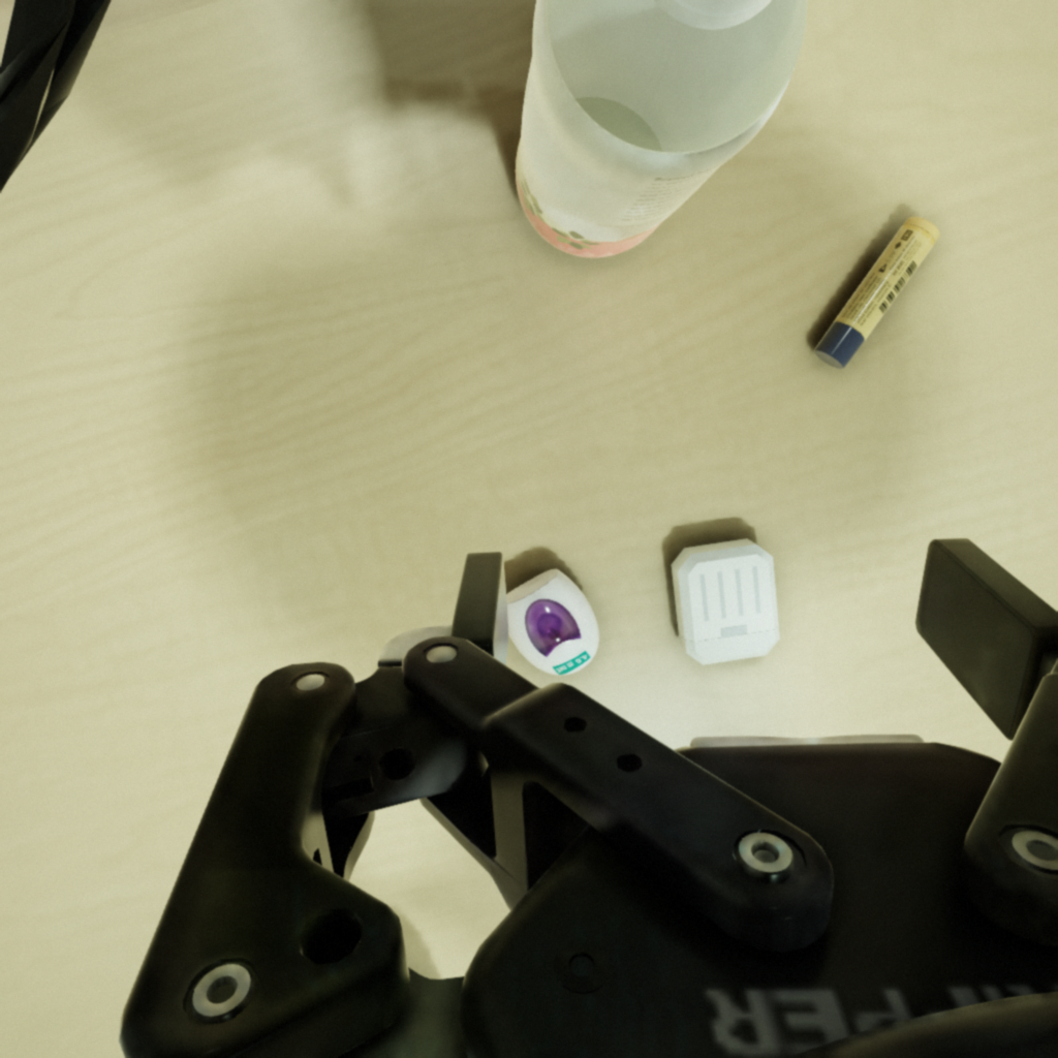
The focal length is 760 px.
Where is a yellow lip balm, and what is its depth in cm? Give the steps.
Location: (907, 261)
Edges: (852, 327), (928, 221)
Apparent size = √((928 - 852)² + (327 - 221)²) = 130 px
True size ≈ 5.3 cm
Distance = focal length · true size / apparent size = 760 · 5.3 / 130 = 31.0 cm
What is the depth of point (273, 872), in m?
0.078
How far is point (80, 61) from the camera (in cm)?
9.0
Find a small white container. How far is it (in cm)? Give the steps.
Location: (535, 609)
Edges: (527, 581), (578, 670)
Apparent size = √((578 - 527)² + (670 - 581)²) = 103 px
True size ≈ 4.7 cm
Distance = focal length · true size / apparent size = 760 · 4.7 / 103 = 34.7 cm
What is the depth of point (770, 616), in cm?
34.9
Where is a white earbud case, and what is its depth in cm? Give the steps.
Location: (710, 584)
Edges: (719, 542), (732, 660)
Apparent size = √((732 - 719)² + (660 - 542)²) = 119 px
True size ≈ 5.4 cm
Distance = focal length · true size / apparent size = 760 · 5.4 / 119 = 34.5 cm
